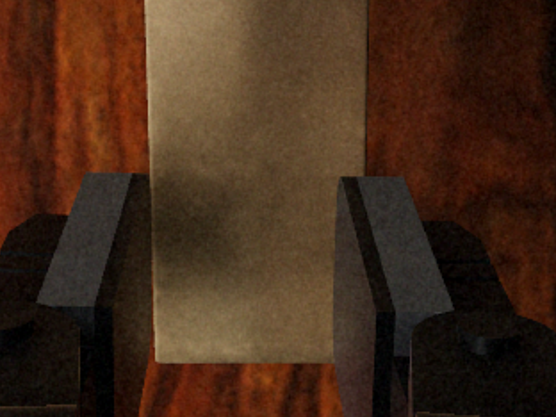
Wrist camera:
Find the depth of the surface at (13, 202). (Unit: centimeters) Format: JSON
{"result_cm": 24.5}
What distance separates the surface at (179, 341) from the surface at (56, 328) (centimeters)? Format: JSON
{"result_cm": 5.8}
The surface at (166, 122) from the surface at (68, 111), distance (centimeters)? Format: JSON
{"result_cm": 8.1}
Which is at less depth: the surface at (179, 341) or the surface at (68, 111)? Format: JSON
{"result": "surface at (179, 341)"}
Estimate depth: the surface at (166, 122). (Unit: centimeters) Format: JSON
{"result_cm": 16.2}
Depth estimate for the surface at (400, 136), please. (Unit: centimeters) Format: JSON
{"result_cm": 24.2}
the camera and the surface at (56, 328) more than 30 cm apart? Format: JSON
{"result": false}
